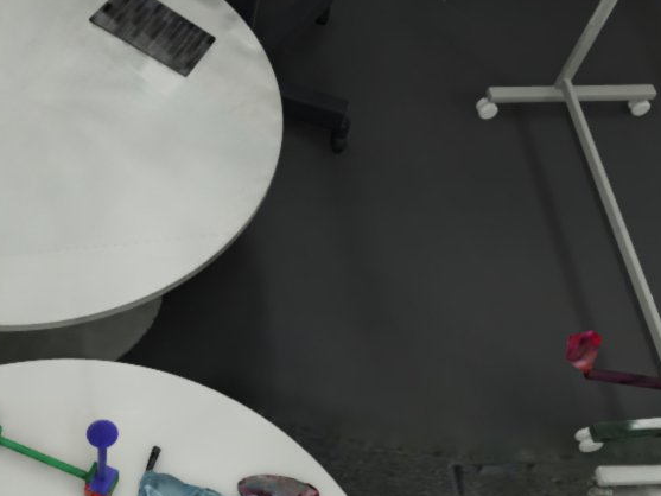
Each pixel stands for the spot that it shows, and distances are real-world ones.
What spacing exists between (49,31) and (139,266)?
2.318 ft

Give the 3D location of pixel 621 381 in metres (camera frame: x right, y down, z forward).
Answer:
(0.336, 0.158, 1.089)

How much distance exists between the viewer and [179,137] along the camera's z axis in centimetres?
204.2

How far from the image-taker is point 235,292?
8.872 feet

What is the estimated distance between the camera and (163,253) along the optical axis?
1.848 m

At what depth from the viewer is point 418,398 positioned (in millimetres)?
2620

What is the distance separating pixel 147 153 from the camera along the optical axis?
6.547 ft

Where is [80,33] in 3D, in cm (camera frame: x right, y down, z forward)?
(-60.4, -51.0, 217.0)

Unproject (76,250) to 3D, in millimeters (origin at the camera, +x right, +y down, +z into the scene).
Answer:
(-519, 6, 1808)

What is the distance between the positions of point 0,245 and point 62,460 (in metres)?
0.487

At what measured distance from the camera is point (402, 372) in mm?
2661

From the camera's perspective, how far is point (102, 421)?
51.85 inches

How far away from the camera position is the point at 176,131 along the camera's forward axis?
80.73 inches

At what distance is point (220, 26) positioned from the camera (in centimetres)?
227.9
